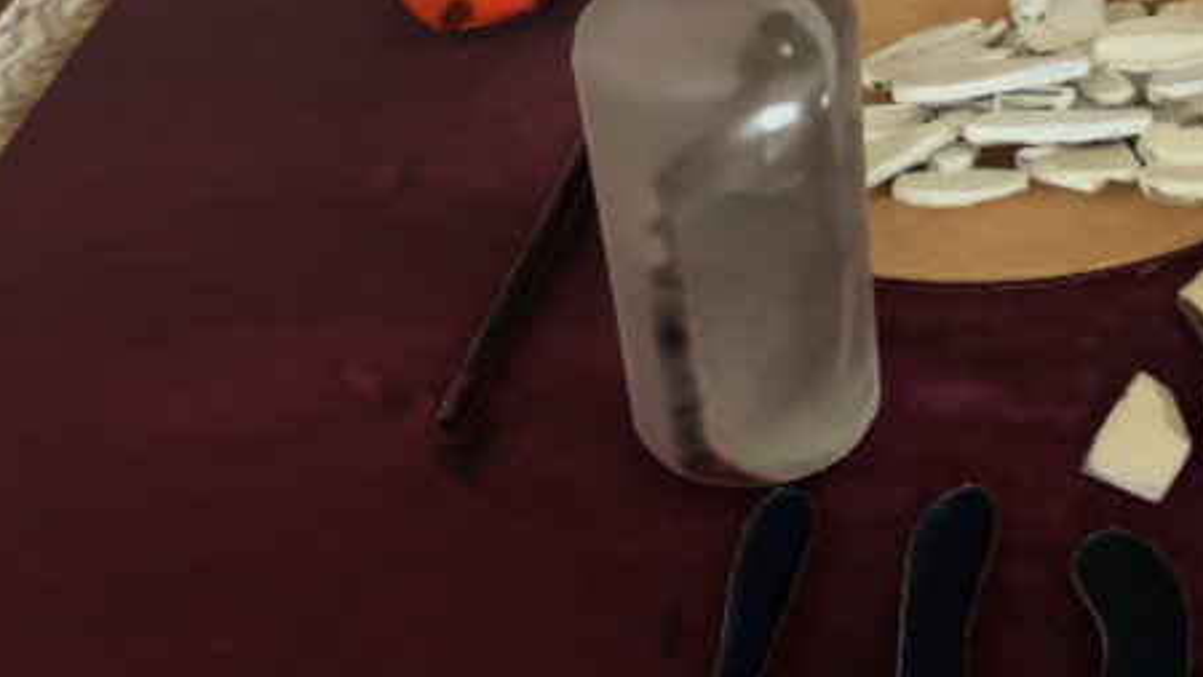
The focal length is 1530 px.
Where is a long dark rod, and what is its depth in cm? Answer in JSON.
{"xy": [493, 351], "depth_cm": 42.6}
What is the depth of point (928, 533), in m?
0.337
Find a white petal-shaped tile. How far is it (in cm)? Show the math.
Location: (971, 78)
Edges: (893, 91), (1087, 58)
Size in the image = √((1087 - 893)² + (91 - 58)²) = 197 px
Real size ≈ 5.4 cm
Distance = focal length · real size / size in the image = 1530 · 5.4 / 197 = 41.9 cm
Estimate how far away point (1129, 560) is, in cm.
31.8
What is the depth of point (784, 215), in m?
0.320
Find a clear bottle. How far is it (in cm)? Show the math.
Location: (704, 220)
Edges: (604, 241), (868, 196)
Size in the image = √((868 - 604)² + (241 - 196)²) = 268 px
Real size ≈ 5.8 cm
Distance = focal length · real size / size in the image = 1530 · 5.8 / 268 = 33.1 cm
